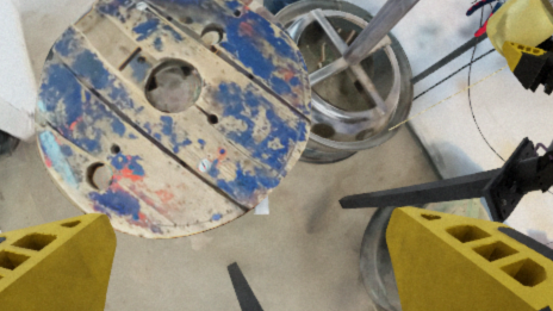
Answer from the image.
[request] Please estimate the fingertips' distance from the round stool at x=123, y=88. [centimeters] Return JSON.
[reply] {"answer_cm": 38.8}
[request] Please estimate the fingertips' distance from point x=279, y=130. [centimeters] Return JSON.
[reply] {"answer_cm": 35.3}
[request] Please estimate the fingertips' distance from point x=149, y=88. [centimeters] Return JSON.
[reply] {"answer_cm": 39.9}
